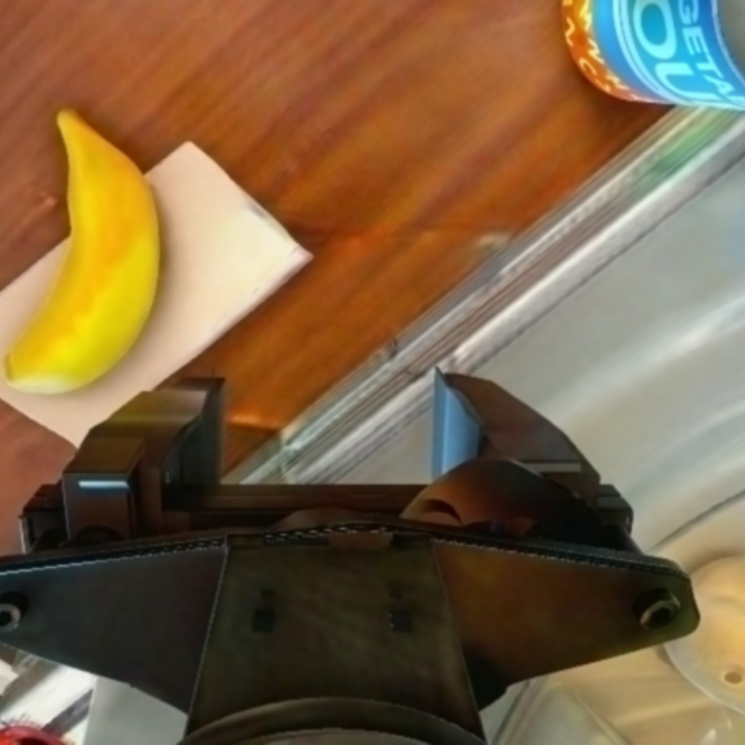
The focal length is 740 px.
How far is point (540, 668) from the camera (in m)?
0.10
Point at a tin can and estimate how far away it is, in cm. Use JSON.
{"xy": [627, 53], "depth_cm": 20.4}
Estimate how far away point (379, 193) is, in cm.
25.0
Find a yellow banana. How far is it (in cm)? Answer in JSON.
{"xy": [104, 249], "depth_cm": 21.4}
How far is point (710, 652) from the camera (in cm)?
17.6
